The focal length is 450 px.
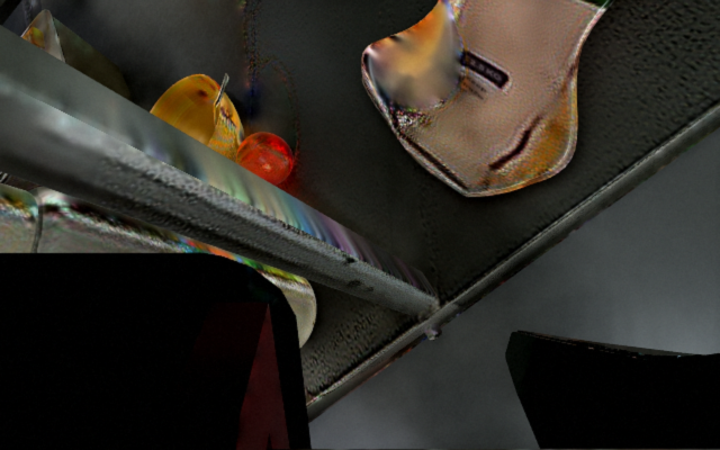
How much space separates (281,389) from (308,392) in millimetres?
326

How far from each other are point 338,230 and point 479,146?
0.148 meters

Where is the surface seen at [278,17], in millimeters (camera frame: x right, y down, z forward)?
(-89, -227, 487)

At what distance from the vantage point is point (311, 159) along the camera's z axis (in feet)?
1.308

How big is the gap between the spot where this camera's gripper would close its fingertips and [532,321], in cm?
18.5

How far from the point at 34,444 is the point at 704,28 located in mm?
359

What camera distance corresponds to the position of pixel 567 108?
281mm

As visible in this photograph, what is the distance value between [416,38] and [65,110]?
0.291 meters

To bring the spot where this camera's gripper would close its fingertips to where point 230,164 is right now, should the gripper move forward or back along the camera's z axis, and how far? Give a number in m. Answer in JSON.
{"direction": "forward", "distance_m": 0.021}

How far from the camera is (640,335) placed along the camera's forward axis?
0.832ft

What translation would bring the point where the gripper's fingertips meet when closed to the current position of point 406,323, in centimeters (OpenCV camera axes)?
(2.9, 3.7, 17.1)

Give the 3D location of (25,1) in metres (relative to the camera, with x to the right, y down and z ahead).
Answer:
(-0.757, -0.505, 1.007)

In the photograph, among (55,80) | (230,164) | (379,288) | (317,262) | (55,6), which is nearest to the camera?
(55,80)

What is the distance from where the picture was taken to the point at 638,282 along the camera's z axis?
0.859ft

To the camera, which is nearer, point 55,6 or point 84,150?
point 84,150

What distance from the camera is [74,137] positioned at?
4.11 inches

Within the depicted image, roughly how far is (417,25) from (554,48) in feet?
0.344

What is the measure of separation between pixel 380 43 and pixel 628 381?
31.1 cm

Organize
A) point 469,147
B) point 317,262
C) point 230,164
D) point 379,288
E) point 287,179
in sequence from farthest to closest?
point 287,179
point 469,147
point 379,288
point 317,262
point 230,164

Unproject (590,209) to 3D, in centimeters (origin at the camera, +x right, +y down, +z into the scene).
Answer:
(14.7, -1.0, 28.5)

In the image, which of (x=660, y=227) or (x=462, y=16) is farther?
(x=462, y=16)

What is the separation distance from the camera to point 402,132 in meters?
0.332

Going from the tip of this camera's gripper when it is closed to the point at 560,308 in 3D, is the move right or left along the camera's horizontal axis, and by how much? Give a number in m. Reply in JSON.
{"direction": "right", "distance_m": 0.122}

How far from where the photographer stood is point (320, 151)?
0.396 m

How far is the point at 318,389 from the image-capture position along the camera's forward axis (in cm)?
32.5

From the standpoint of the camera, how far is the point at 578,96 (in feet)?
0.969

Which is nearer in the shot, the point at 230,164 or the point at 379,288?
the point at 230,164
